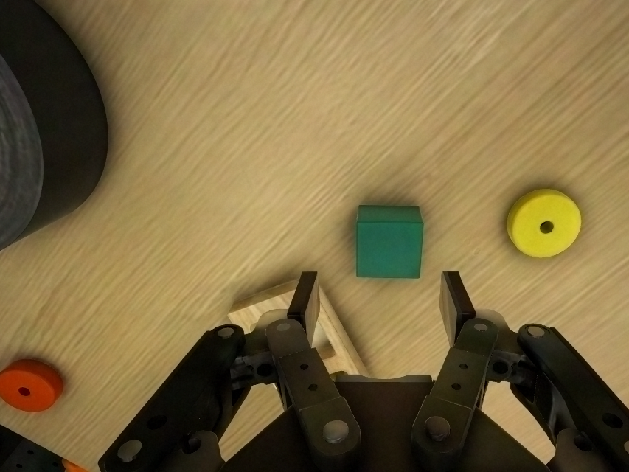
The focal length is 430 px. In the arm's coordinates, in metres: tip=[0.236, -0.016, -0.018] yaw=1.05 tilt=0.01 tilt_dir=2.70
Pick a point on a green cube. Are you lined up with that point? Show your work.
Green cube: pixel (391, 227)
Going straight down, the gripper lands at: (379, 263)
Offset right in the image ≈ 0.006 m
Offset up in the image ≈ 0.020 m
Image right, in the arm's axes = (cos(yaw), sin(yaw)) = (cos(1.05), sin(1.05)) = (0.498, 0.867)
Image up, in the arm's axes = (-sin(yaw), cos(yaw)) = (-0.867, 0.498)
Move = offset right × image right + offset up × image up = 0.006 × (0.498, 0.867) + 0.020 × (-0.867, 0.498) = (-0.014, 0.015) m
Target = tip + move = (0.236, -0.016) + (-0.014, 0.015) = (0.222, -0.001) m
Distance to move = √((-0.014)² + 0.015²) = 0.021 m
Lined up (within 0.02 m)? 0.021 ≥ 0.02, so no
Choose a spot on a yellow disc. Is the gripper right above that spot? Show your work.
Yellow disc: pixel (529, 209)
Going straight down, the gripper lands at: (379, 263)
Offset right in the image ≈ 0.078 m
Offset up in the image ≈ 0.024 m
Image right, in the arm's axes = (cos(yaw), sin(yaw)) = (cos(1.05), sin(1.05)) = (0.498, 0.867)
Image up, in the arm's axes = (-sin(yaw), cos(yaw)) = (-0.867, 0.498)
Move = offset right × image right + offset up × image up = 0.078 × (0.498, 0.867) + 0.024 × (-0.867, 0.498) = (0.018, 0.080) m
Target = tip + move = (0.236, -0.016) + (0.018, 0.080) = (0.254, 0.064) m
Distance to move = √(0.018² + 0.080²) = 0.082 m
Lined up (within 0.02 m)? 0.082 ≥ 0.02, so no
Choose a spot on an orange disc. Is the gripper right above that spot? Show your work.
Orange disc: pixel (26, 391)
Going straight down, the gripper lands at: (379, 263)
Offset right in the image ≈ -0.228 m
Offset up in the image ≈ -0.102 m
Image right, in the arm's axes = (cos(yaw), sin(yaw)) = (cos(1.05), sin(1.05)) = (0.498, 0.867)
Image up, in the arm's axes = (-sin(yaw), cos(yaw)) = (-0.867, 0.498)
Move = offset right × image right + offset up × image up = -0.228 × (0.498, 0.867) + (-0.102) × (-0.867, 0.498) = (-0.025, -0.248) m
Target = tip + move = (0.236, -0.016) + (-0.025, -0.248) = (0.211, -0.264) m
Distance to move = √((-0.025)² + (-0.248)²) = 0.249 m
Lined up (within 0.02 m)? 0.249 ≥ 0.02, so no
